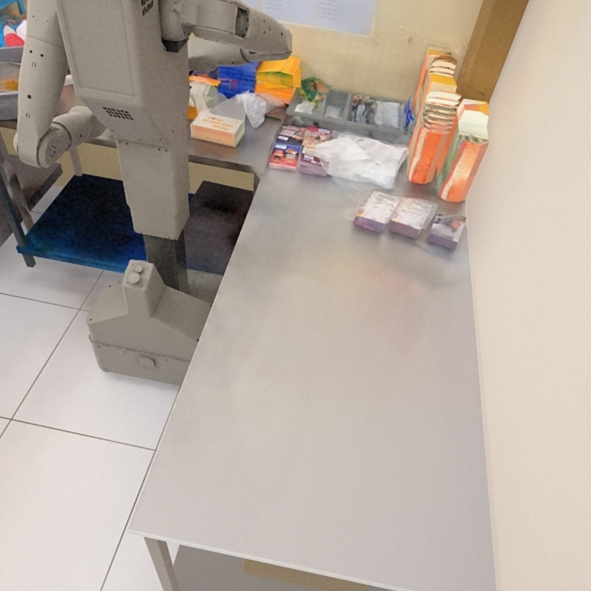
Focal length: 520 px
Query: which one closer to camera, the point at (138, 119) or the point at (260, 55)? Answer in a sentence.
Result: The closer one is the point at (138, 119).
Query: Give me the range from the camera to the point at (231, 66). In m, please. Tell me briefly.
Result: Maybe 2.22 metres.
Query: Give me the direct distance from the point at (231, 66) to the point at (138, 119). In m, please. Tell me briefly.
Result: approx 0.94 metres
Query: How much farther off is the point at (194, 299) than the point at (99, 94)? In m, please. Answer in a sentence.
Result: The point at (194, 299) is 0.72 metres farther back.
Query: How far away from the viewer does the point at (117, 68) sit? In m, please. Tell me briefly.
Result: About 1.29 metres.
Query: Say the depth of the point at (508, 23). In m, please. Tell me briefly.
Result: About 1.76 metres from the camera.
